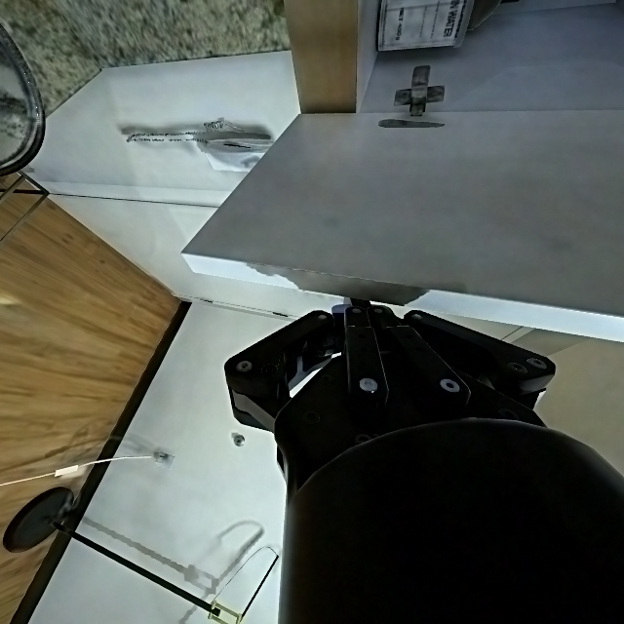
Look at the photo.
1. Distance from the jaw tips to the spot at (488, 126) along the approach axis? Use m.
0.120
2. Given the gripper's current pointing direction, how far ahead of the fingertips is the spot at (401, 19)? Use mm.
273
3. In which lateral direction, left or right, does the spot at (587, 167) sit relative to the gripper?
right
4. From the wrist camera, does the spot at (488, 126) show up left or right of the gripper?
right
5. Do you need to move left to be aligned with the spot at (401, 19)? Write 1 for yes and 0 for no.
0
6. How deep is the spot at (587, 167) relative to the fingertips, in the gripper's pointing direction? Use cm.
4.0
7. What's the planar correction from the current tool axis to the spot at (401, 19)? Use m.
0.084 to the right / 0.240 up
